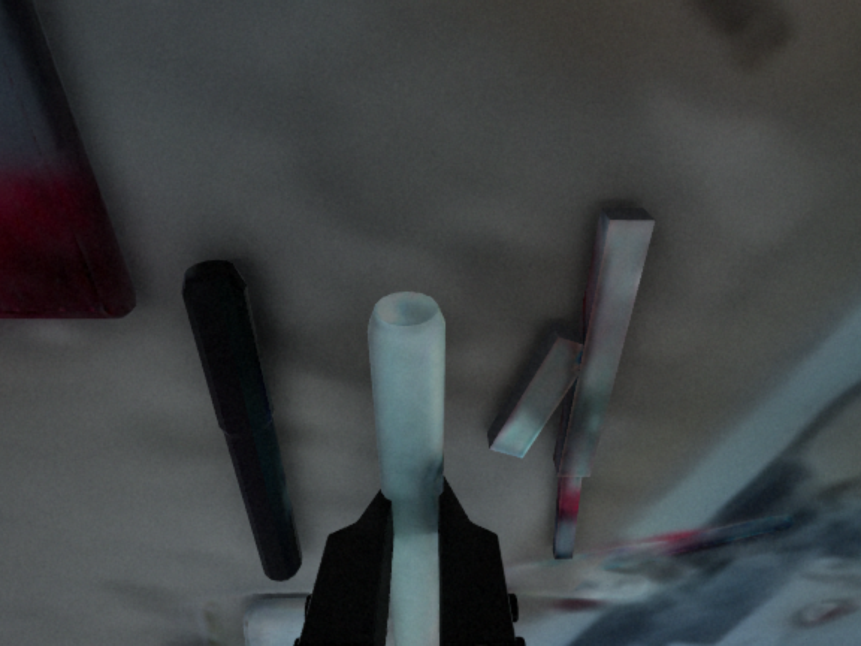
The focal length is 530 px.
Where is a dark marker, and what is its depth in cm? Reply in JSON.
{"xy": [265, 497], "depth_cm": 17.3}
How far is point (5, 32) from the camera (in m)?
0.10
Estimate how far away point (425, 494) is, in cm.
12.3
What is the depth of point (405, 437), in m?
0.11
